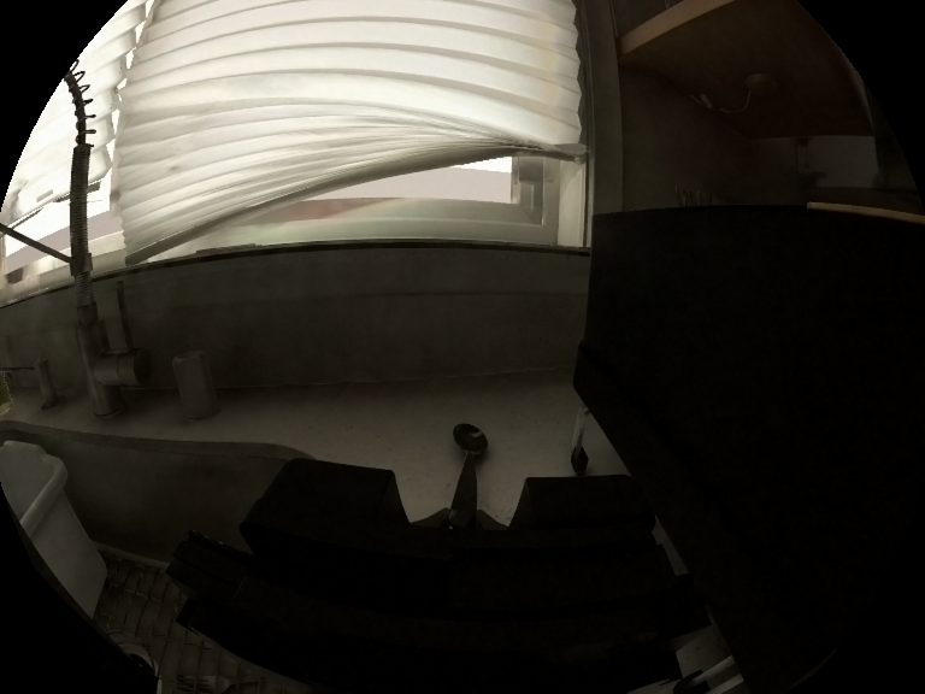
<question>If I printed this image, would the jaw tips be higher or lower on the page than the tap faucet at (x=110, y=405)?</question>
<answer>Lower.</answer>
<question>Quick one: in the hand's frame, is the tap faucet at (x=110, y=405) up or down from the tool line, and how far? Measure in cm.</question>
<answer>2.3 cm down.</answer>
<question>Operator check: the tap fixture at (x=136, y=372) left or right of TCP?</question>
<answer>Left.</answer>
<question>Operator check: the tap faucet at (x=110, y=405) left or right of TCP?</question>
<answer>Left.</answer>
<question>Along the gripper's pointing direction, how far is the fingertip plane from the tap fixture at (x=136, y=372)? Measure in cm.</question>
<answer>About 8.8 cm.</answer>
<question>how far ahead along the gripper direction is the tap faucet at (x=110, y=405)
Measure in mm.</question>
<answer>About 64 mm.</answer>
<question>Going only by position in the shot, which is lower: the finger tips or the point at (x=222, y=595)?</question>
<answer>The point at (x=222, y=595).</answer>
